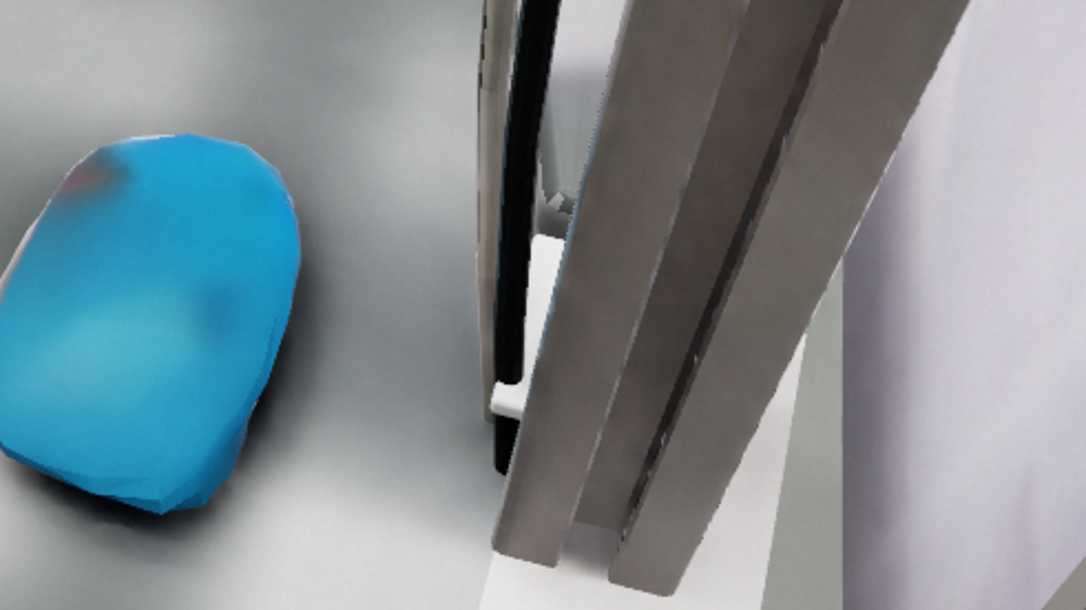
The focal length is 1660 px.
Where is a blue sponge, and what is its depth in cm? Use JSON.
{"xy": [151, 354], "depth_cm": 26.0}
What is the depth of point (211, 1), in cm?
32.3
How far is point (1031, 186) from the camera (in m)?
0.278
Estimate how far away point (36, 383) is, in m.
0.258
